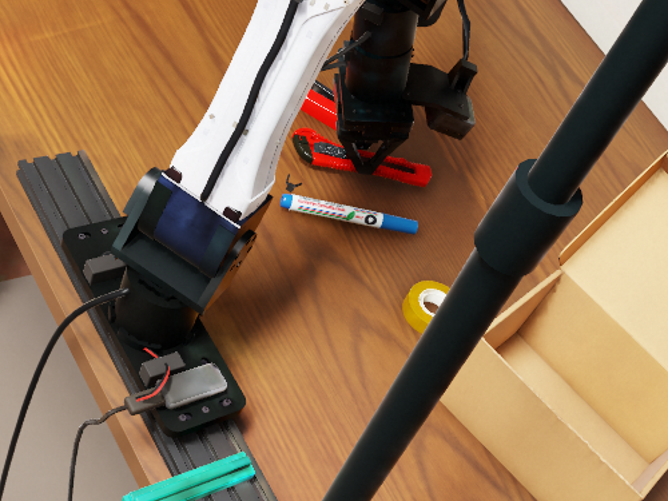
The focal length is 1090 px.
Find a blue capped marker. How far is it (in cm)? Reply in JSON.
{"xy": [376, 222], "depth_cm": 107.0}
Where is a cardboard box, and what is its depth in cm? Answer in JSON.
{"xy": [577, 388], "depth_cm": 105.2}
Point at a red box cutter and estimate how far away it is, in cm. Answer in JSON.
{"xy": [327, 151], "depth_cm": 108.3}
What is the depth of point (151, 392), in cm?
79.3
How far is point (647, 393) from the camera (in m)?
1.003
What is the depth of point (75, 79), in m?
1.042
